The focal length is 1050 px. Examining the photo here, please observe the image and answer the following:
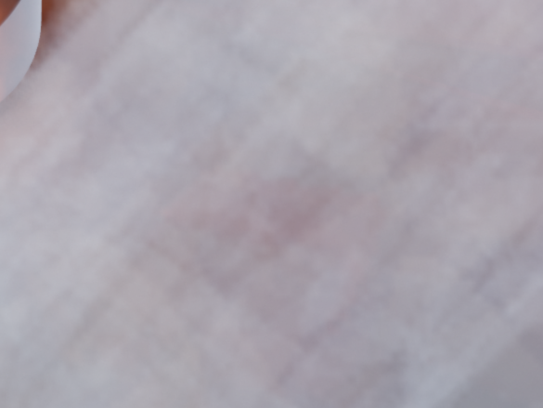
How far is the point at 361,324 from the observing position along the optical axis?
344mm

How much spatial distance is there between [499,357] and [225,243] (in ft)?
0.328

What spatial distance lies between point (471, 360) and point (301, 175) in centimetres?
8.4

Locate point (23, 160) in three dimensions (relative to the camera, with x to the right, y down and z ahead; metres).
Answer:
(-0.076, -0.013, 0.323)

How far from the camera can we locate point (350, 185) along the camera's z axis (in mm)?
345

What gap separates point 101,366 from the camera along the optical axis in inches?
12.81

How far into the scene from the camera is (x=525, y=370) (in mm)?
355

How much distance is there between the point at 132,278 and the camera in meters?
0.329

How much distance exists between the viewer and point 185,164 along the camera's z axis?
0.334m

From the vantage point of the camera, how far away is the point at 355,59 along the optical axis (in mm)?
348

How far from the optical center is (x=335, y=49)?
34.6cm

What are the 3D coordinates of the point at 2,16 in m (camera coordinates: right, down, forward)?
(-0.057, -0.040, 0.219)

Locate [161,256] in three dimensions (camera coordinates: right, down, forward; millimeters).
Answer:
(-34, 16, 331)

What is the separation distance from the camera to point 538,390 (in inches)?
14.01
